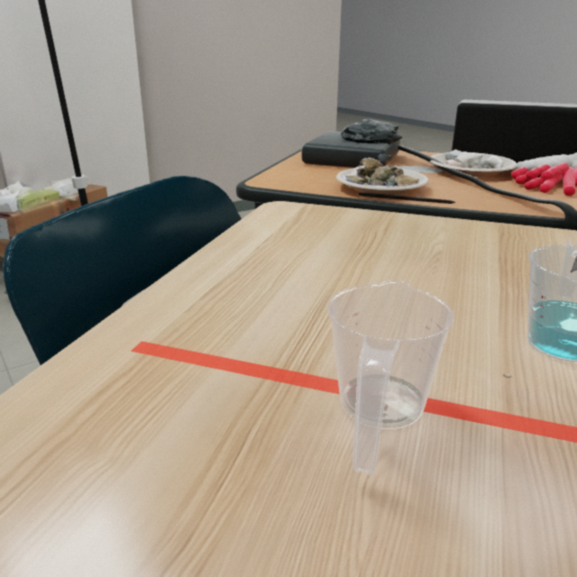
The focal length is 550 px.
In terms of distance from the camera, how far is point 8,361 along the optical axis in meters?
1.890

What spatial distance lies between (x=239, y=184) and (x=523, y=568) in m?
0.892

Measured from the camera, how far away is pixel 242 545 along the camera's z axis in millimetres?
327

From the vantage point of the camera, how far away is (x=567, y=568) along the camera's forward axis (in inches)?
12.38

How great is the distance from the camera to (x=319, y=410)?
1.460 feet

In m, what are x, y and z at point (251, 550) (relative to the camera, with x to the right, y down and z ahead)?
(-0.022, 0.155, 0.324)

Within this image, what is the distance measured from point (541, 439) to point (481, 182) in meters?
0.753

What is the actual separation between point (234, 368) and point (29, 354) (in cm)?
167.5

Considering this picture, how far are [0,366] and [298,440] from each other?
1756 millimetres

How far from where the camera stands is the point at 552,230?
862 millimetres

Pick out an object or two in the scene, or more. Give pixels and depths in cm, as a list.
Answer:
- clear measuring cup (389, 352): 37.7 cm

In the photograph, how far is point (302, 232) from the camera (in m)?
0.847

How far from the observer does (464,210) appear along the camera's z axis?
3.069 feet

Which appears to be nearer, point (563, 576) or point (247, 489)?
point (563, 576)

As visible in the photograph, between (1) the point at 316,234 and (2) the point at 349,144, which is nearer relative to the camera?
(1) the point at 316,234

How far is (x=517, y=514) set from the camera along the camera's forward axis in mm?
350

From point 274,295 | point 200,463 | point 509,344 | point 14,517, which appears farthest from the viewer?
point 274,295

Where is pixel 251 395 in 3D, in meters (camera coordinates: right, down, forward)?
(-0.031, 0.090, 0.463)
